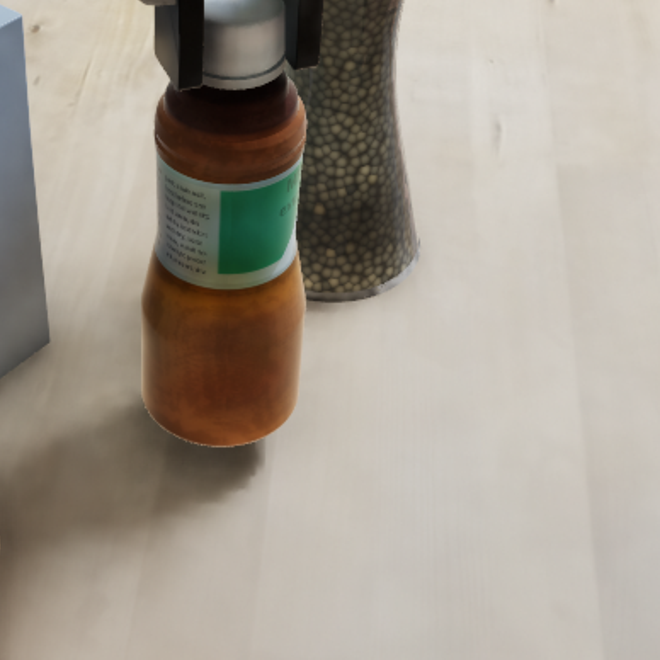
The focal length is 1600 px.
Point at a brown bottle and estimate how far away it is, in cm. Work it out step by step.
Pixel: (199, 324)
Endpoints: (149, 258), (298, 258)
Apparent size = 298 - 149 = 149 px
Actual size ≈ 4.5 cm
Depth = focal length × actual size / apparent size = 1600 × 4.5 / 149 = 48.3 cm
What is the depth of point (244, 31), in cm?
42.6
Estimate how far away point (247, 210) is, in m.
0.451
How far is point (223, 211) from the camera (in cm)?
45.1
